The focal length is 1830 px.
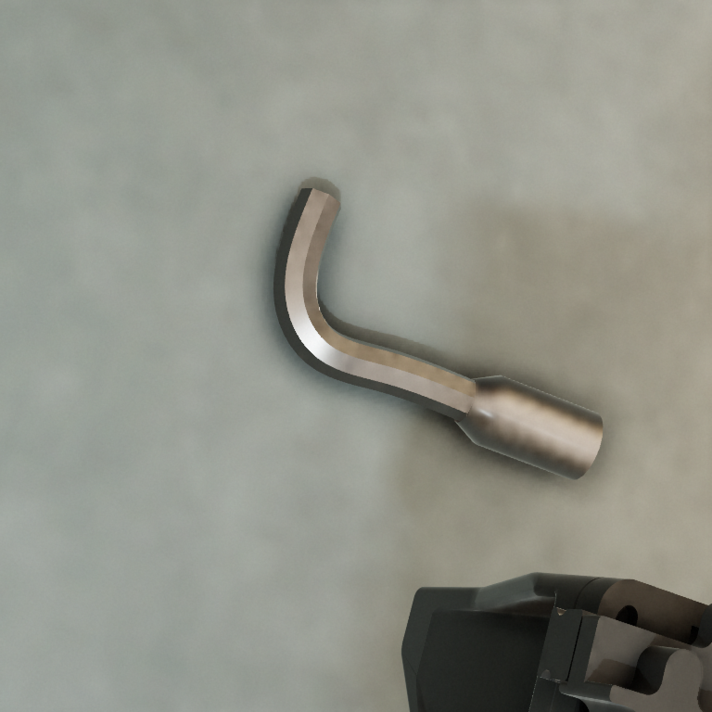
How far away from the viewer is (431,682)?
302 mm

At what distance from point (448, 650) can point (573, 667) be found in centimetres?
7.9

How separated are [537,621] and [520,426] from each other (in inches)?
4.46

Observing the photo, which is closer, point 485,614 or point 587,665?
point 587,665

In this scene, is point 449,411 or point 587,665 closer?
point 587,665

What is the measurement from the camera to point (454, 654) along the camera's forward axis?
29.9 cm

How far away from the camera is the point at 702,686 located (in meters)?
0.23

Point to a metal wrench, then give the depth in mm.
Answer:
(511,428), 389 mm

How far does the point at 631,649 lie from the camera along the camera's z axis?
0.22 metres

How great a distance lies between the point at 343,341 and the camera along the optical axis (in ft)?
1.25

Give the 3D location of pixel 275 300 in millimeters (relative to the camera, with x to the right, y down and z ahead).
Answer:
(-17, -11, 380)

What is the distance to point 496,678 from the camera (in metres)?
0.28

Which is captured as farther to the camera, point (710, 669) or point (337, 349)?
point (337, 349)

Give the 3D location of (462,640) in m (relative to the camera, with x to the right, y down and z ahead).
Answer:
(0.017, 0.046, 0.298)

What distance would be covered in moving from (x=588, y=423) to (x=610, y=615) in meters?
0.16

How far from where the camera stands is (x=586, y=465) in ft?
1.30

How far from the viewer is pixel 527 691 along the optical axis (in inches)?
10.85

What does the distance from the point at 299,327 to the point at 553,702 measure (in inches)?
6.05
